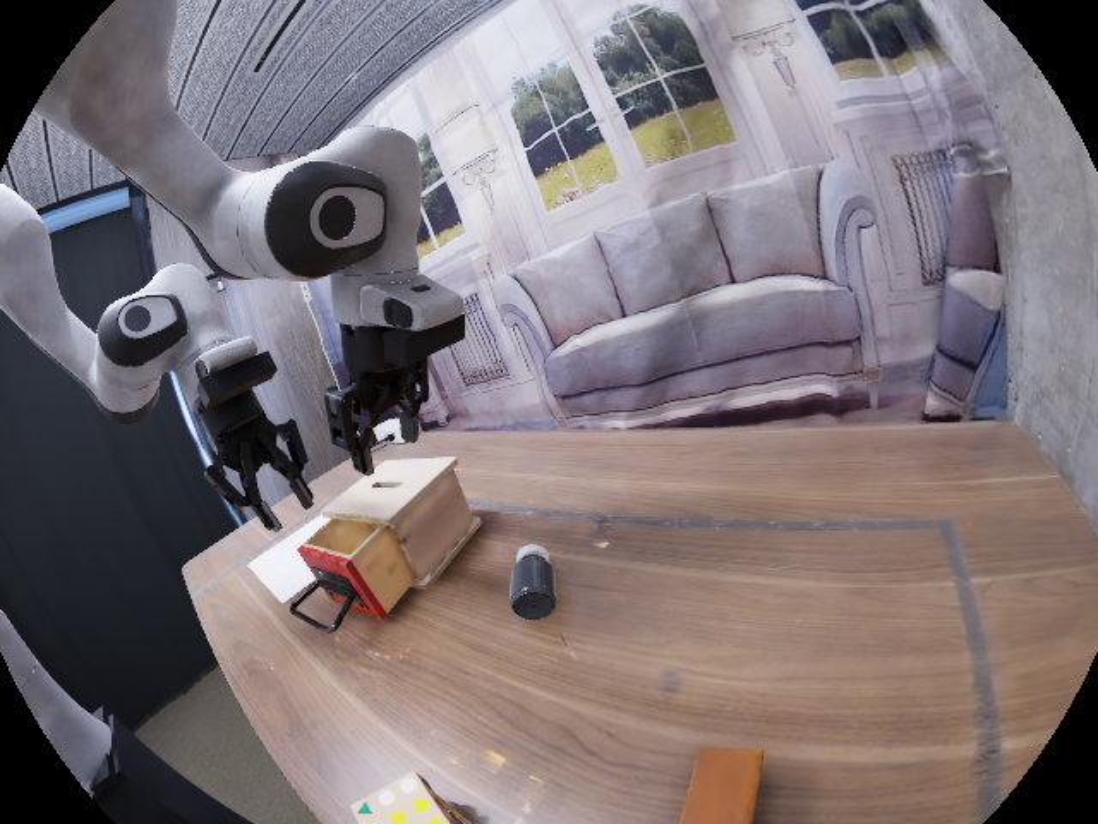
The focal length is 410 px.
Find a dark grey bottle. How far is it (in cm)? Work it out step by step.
Position in the image: (536, 582)
Opposite edges: (509, 587), (555, 587)
Size in pixels = 555 - 509 = 46 px
Actual size ~ 4.5 cm
Depth = focal length * actual size / size in pixels = 410 * 4.5 / 46 = 40.1 cm
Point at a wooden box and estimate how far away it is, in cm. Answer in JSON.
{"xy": [422, 488], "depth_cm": 48.5}
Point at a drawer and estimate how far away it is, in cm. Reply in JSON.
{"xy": [354, 575], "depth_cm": 38.9}
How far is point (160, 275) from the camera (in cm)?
31.1
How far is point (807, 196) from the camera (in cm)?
45.6
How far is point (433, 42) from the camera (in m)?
1.262
